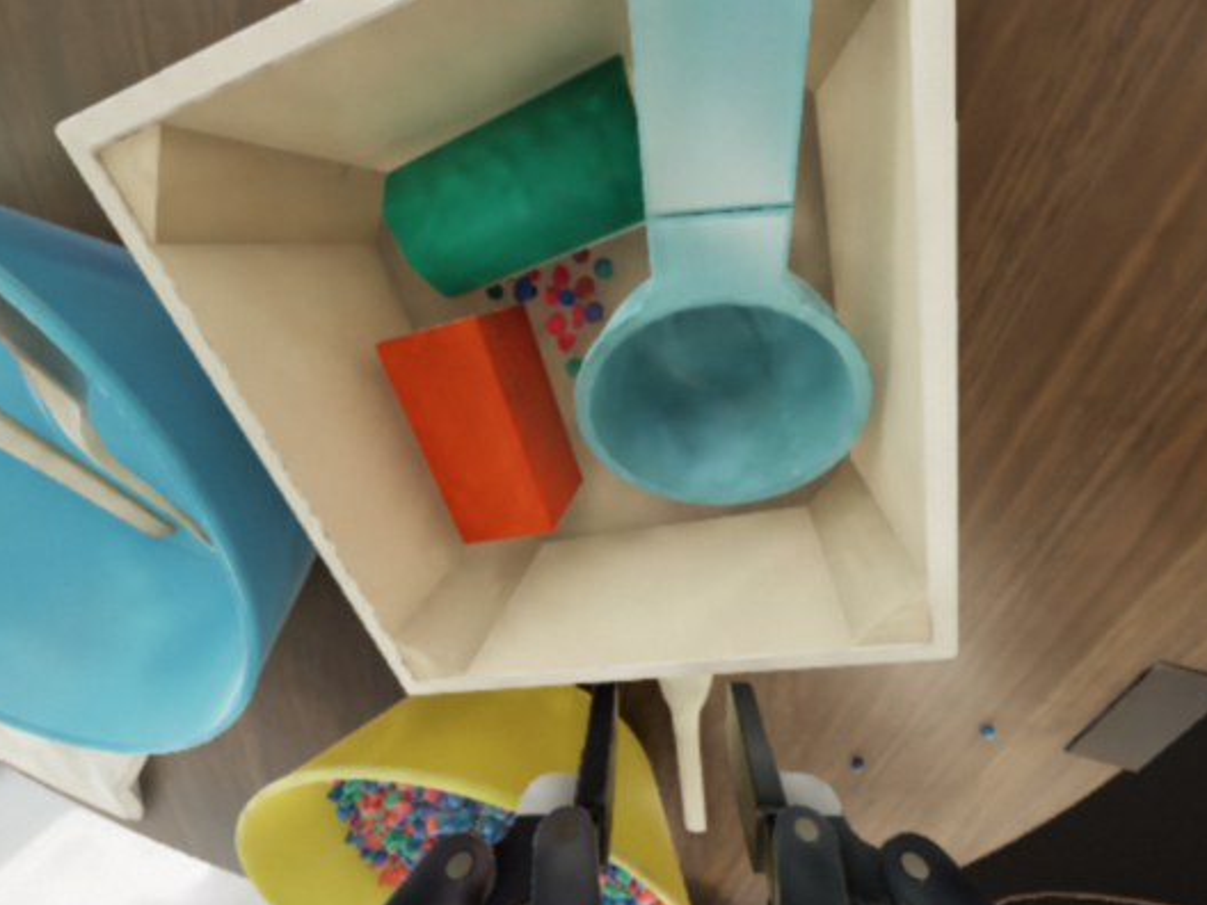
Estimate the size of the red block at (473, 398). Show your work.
Real size ≈ 5.9 cm
Opposite edges: (448, 322), (520, 536)
Apparent size = √((520 − 448)² + (536 − 322)²) = 226 px
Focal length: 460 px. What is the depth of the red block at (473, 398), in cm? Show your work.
Depth = focal length × real size / apparent size = 460 × 5.9 / 226 = 12.0 cm
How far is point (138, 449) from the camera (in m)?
0.177
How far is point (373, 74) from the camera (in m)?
0.075
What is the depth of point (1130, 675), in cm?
16.1
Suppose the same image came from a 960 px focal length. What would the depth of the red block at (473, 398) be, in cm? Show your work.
Depth = focal length × real size / apparent size = 960 × 5.9 / 226 = 25.1 cm
